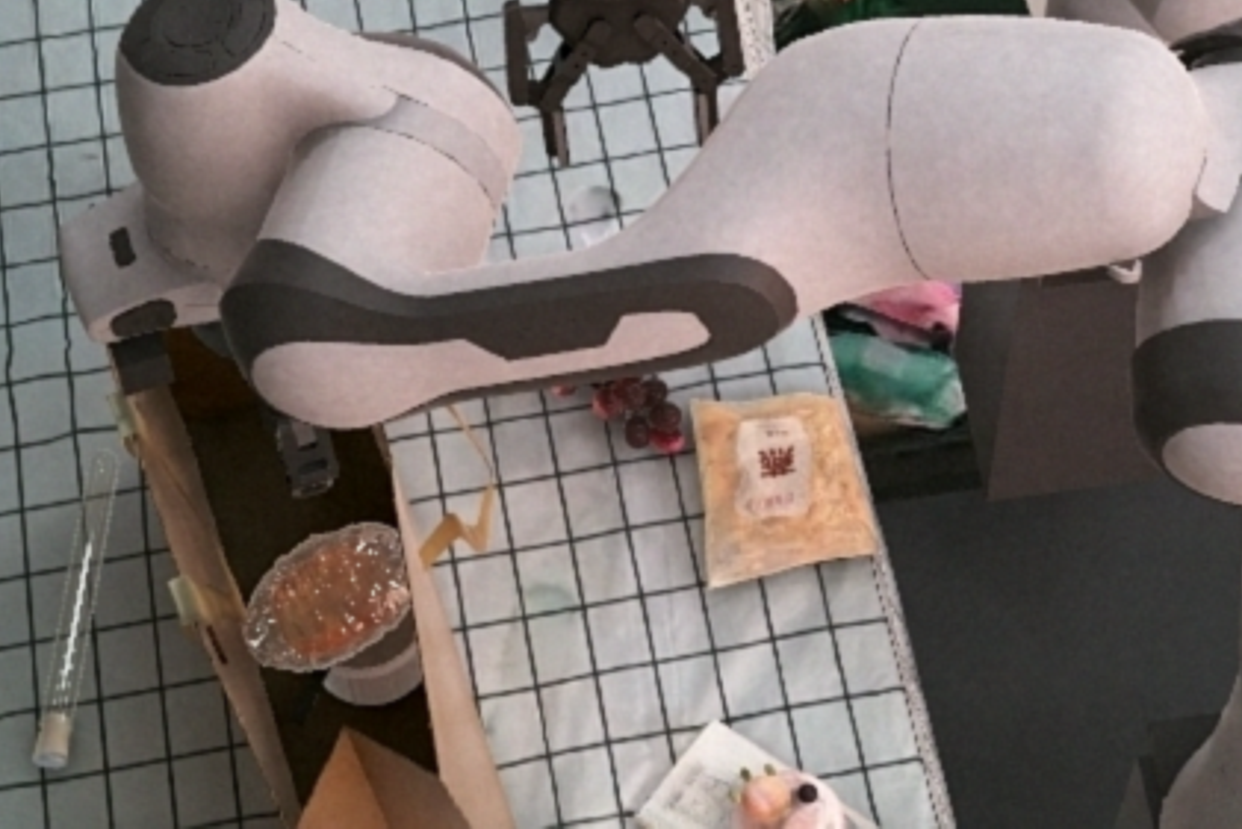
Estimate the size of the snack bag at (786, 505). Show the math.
Actual size: about 11.8 cm
Edges: (776, 395), (793, 566)
Size in pixels = sqrt((793 - 776)^2 + (566 - 395)^2) = 172 px
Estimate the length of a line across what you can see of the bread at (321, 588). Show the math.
Actual size: about 7.7 cm
Edges: (309, 537), (338, 660)
Size in pixels = sqrt((338 - 309)^2 + (660 - 537)^2) = 126 px
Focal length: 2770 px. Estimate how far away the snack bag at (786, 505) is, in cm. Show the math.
Depth = focal length * actual size / size in pixels = 2770 * 11.8 / 172 = 190.0 cm
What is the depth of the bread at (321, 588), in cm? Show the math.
Depth = focal length * actual size / size in pixels = 2770 * 7.7 / 126 = 169.3 cm
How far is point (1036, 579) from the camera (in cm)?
240.5
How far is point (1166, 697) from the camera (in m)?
2.345
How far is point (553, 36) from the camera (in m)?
2.031
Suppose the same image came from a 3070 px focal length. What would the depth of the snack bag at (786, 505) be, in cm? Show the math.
Depth = focal length * actual size / size in pixels = 3070 * 11.8 / 172 = 210.6 cm
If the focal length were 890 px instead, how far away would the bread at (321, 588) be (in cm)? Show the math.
Depth = focal length * actual size / size in pixels = 890 * 7.7 / 126 = 54.4 cm
